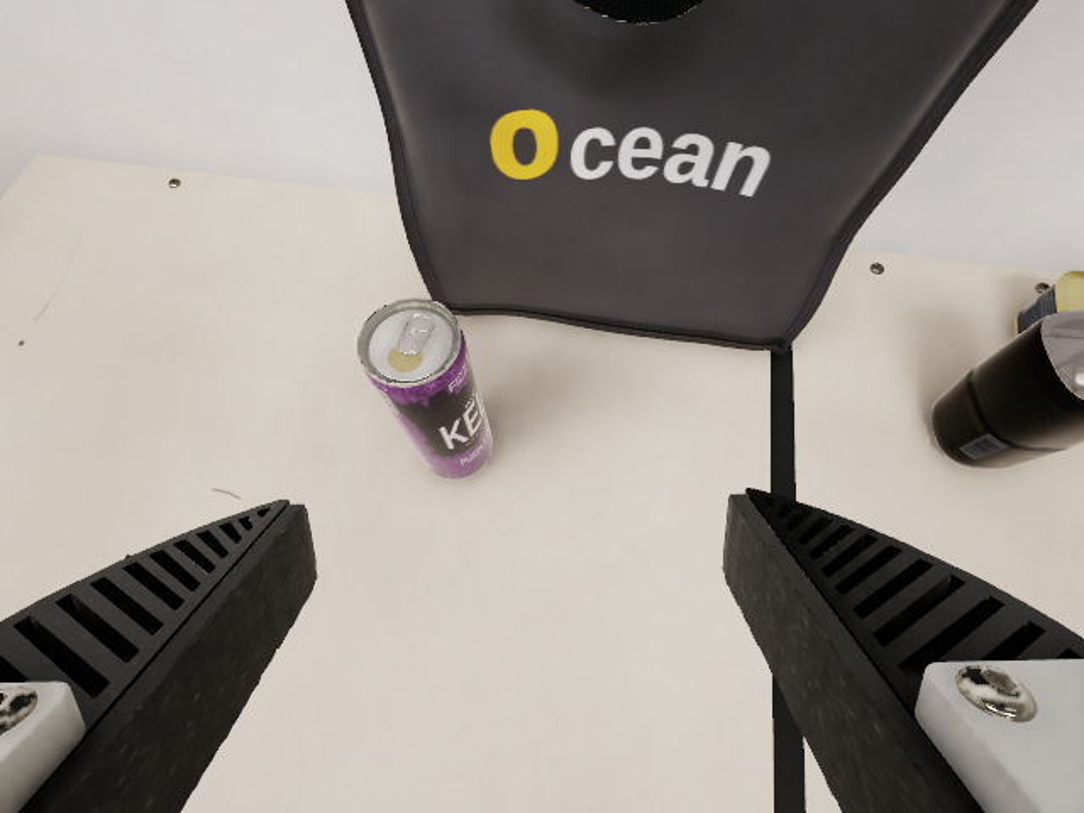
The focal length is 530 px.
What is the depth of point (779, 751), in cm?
32.5
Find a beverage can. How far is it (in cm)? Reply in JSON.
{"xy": [424, 373], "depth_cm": 27.4}
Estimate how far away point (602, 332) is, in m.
0.459
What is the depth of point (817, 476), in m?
0.400
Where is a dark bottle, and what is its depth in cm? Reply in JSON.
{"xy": [1028, 371], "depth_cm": 32.0}
